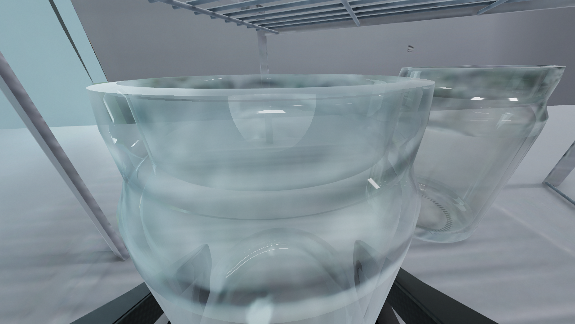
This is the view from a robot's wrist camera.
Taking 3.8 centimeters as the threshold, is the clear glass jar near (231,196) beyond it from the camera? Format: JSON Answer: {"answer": false}
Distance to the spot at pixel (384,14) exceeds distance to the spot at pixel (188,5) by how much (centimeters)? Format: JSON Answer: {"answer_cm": 4.3}
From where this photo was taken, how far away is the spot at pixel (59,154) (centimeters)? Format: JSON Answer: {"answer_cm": 8.7}
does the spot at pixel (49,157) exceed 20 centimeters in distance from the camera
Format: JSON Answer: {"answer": false}
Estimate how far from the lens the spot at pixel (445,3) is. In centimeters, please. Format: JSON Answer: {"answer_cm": 12.9}
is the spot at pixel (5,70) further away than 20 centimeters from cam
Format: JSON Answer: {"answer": false}
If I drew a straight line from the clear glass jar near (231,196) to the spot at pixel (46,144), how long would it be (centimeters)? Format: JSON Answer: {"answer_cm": 12.4}
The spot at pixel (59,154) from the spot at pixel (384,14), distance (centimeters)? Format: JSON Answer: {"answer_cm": 24.3}
